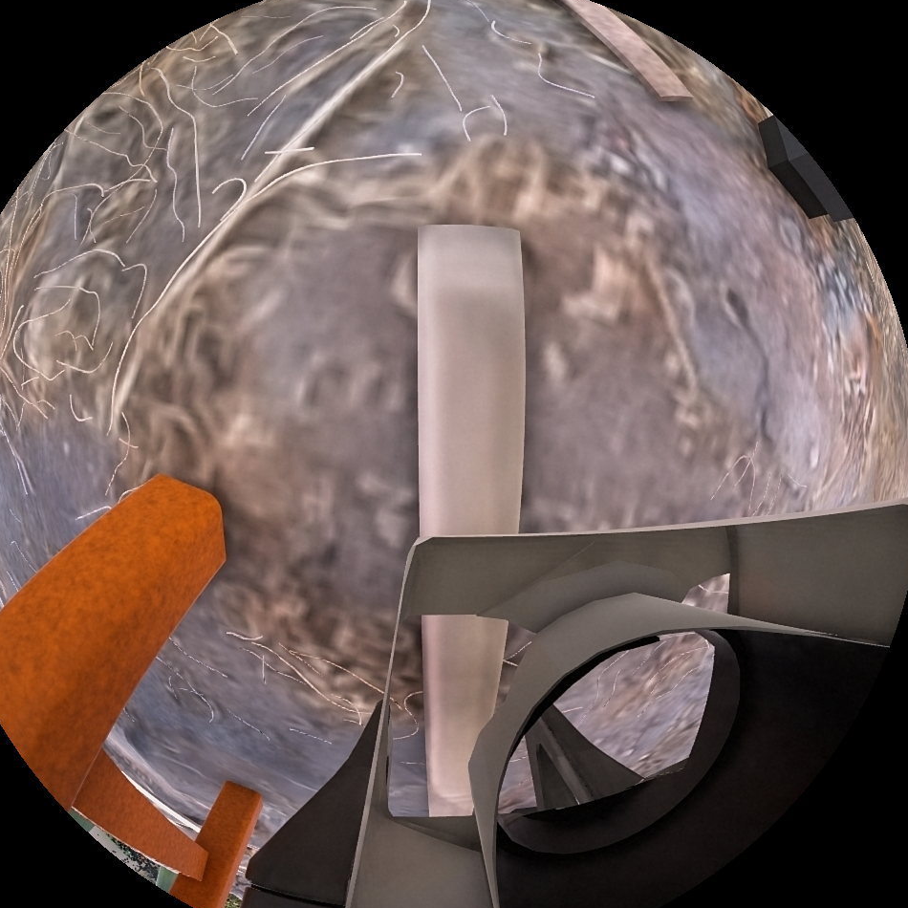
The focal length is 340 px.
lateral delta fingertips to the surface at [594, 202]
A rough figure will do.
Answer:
4 cm to the right.
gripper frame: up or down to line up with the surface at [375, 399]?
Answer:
Up.
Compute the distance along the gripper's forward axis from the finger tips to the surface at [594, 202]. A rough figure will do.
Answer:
3 cm.
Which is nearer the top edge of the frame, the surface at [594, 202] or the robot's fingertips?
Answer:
The surface at [594, 202].
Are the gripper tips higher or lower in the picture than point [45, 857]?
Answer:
Higher.
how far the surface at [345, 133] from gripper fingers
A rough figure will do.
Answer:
20 cm.
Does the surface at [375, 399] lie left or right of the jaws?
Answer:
Left.
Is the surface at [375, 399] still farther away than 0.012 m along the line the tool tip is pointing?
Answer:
Yep.
